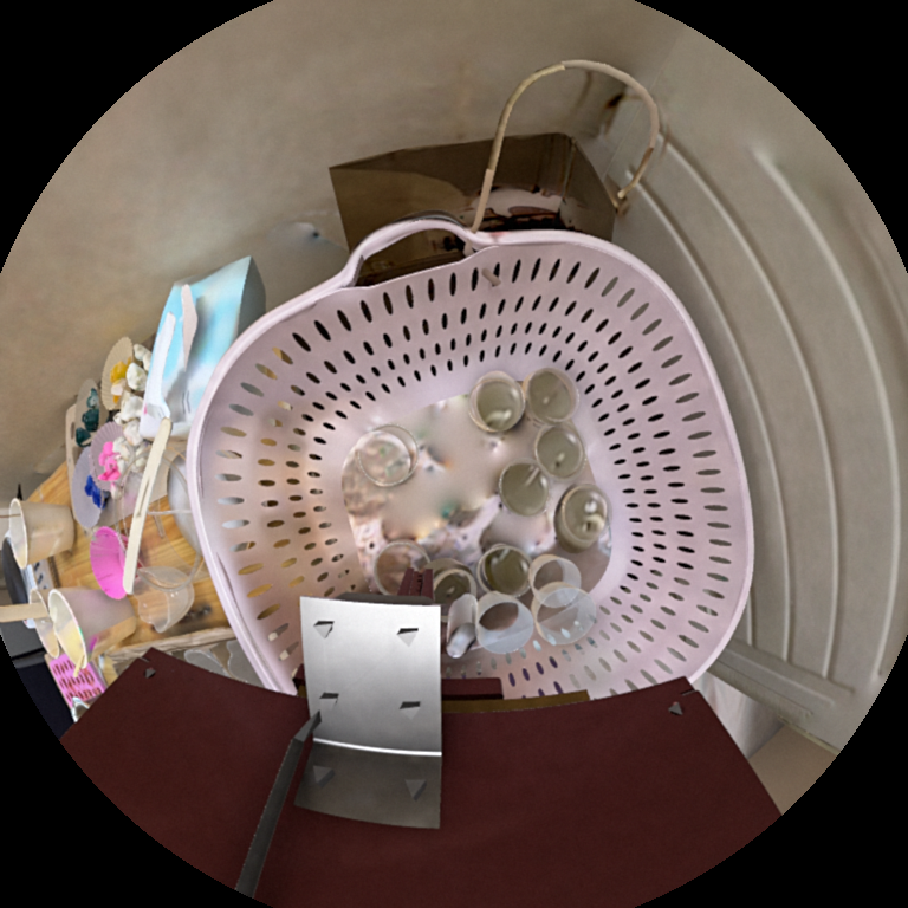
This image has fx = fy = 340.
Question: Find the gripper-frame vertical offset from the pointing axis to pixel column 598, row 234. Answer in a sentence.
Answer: Move the gripper 221 millimetres up.

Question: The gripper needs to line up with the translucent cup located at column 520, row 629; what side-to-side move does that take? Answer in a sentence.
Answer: That's 68 millimetres right.

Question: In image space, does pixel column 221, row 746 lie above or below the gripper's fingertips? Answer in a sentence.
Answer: Pixel column 221, row 746 appears below the gripper's fingertips in the image.

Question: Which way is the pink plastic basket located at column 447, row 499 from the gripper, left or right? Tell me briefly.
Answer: Looks like right.

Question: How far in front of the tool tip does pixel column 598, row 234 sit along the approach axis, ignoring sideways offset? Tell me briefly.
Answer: About 99 millimetres.

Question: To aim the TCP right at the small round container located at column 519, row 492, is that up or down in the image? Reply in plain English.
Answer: Up, toward the small round container located at column 519, row 492.

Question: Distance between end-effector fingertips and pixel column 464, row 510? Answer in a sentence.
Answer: The gap is 106 millimetres.

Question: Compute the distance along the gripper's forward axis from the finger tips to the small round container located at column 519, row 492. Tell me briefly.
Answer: 96 millimetres or so.

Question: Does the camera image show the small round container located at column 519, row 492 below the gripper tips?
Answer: No.

